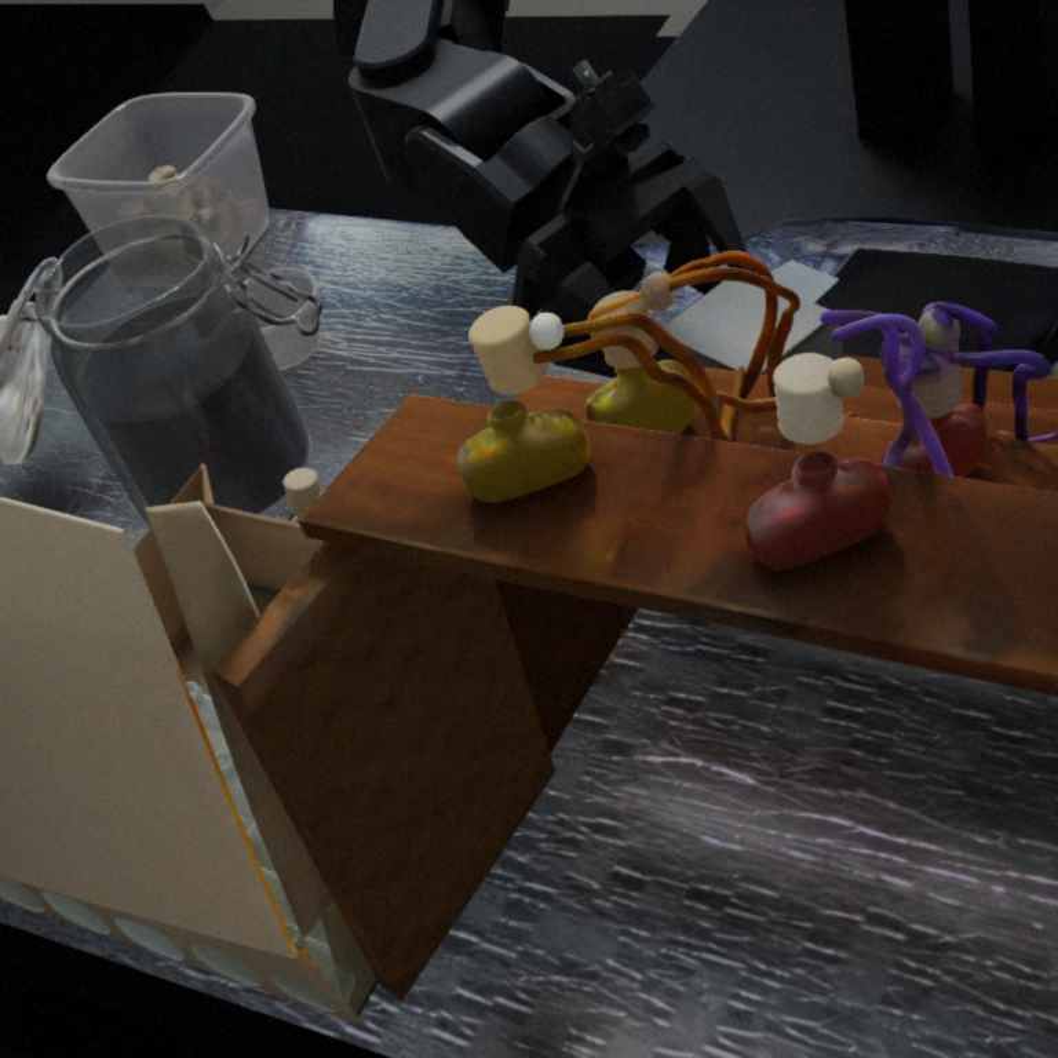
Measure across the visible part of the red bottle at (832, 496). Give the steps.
True span ≈ 4.2 cm
Opposite edges: (745, 532), (885, 476)
Apparent span = sqrt((885 - 745)^2 + (532 - 476)^2) = 151 px
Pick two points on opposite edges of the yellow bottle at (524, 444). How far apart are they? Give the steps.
True span ≈ 4.1 cm
Opposite edges: (459, 466), (582, 425)
Apparent span = sqrt((582 - 459)^2 + (466 - 425)^2) = 130 px
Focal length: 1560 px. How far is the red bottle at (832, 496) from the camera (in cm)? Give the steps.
Depth = focal length * true span / apparent span = 1560 * 4.2 / 151 = 43.4 cm
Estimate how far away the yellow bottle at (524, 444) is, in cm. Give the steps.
Depth = focal length * true span / apparent span = 1560 * 4.1 / 130 = 49.2 cm
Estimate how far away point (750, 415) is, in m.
0.592
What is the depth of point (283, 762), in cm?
52.2
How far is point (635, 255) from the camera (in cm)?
80.0
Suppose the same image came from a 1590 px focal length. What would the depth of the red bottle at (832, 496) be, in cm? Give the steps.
Depth = focal length * true span / apparent span = 1590 * 4.2 / 151 = 44.2 cm
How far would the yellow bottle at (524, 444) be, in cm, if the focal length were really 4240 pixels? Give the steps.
Depth = focal length * true span / apparent span = 4240 * 4.1 / 130 = 133.7 cm
